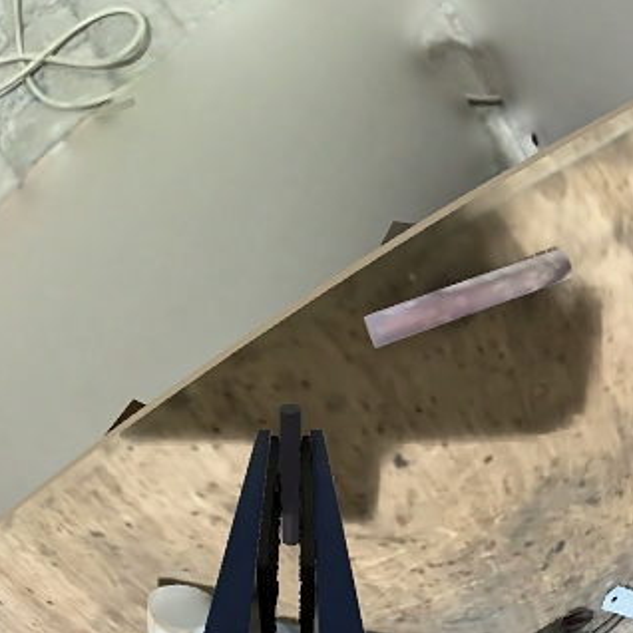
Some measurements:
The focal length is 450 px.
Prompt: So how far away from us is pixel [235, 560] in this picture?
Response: 0.069 m

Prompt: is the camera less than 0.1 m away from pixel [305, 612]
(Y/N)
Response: Y

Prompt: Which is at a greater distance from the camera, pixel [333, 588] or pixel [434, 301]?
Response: pixel [434, 301]

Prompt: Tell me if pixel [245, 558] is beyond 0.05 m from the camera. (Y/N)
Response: Y

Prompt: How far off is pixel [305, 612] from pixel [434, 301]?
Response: 0.094 m

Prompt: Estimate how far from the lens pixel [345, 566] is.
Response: 0.068 m

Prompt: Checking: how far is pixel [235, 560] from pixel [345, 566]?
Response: 0.019 m

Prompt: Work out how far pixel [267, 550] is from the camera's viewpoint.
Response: 0.073 m

